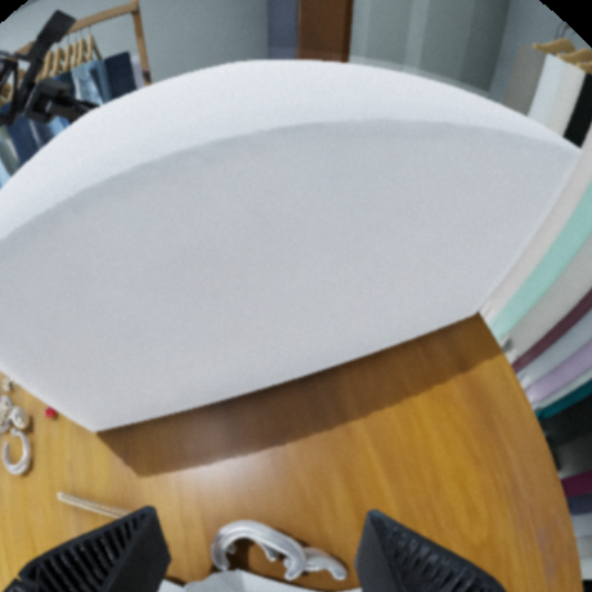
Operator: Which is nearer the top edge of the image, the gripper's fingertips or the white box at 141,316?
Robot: The white box at 141,316.
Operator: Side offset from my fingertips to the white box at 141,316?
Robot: 3.7 cm left.
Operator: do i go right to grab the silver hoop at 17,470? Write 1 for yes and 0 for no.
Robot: 0
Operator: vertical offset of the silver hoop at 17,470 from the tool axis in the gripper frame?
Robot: 3.1 cm down.
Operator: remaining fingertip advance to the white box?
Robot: About 1.2 cm.
